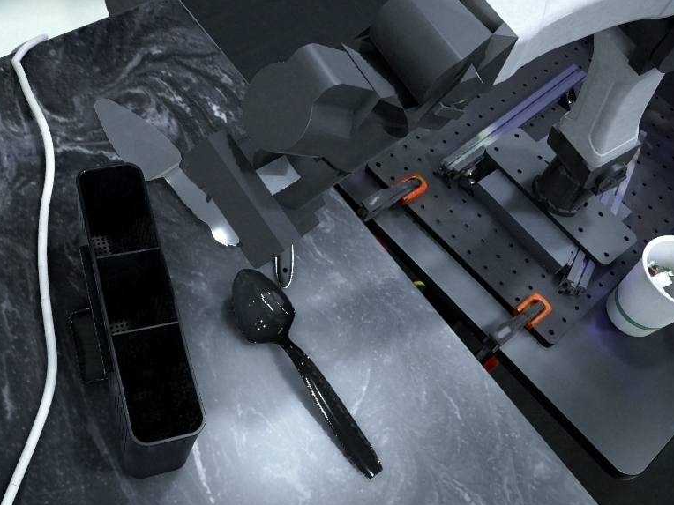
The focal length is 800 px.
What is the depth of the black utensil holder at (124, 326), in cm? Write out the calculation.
Real size ≈ 27.9 cm
Edges: (84, 168), (162, 473)
Apparent size = √((162 − 84)² + (473 − 168)²) = 315 px
Distance from the camera = focal length × real size / apparent size = 800 × 27.9 / 315 = 70.9 cm
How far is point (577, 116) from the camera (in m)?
0.823
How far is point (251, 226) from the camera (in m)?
0.526
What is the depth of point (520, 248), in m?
0.975
